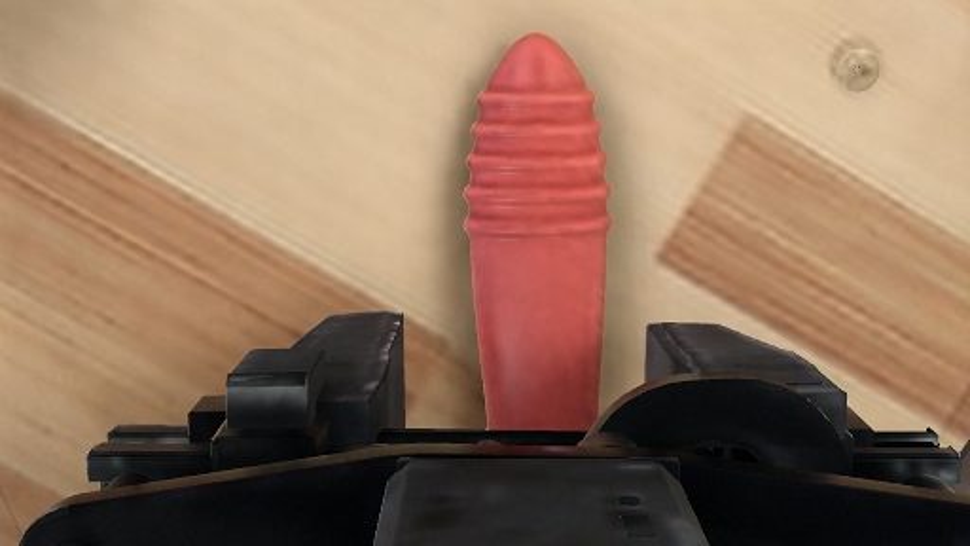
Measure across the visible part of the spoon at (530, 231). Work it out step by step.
True size ≈ 2.2 cm
Opposite edges: (468, 231), (608, 231)
Size in the image = 608 − 468 = 140 px
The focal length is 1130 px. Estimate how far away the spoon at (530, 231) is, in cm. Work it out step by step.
Distance from the camera = focal length × true size ÷ size in the image = 1130 × 2.2 ÷ 140 = 17.8 cm
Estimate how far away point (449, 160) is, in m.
0.194
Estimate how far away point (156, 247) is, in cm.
19.7
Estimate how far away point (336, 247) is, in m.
0.197
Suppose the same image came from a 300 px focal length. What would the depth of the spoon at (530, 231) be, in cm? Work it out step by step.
Distance from the camera = focal length × true size ÷ size in the image = 300 × 2.2 ÷ 140 = 4.7 cm
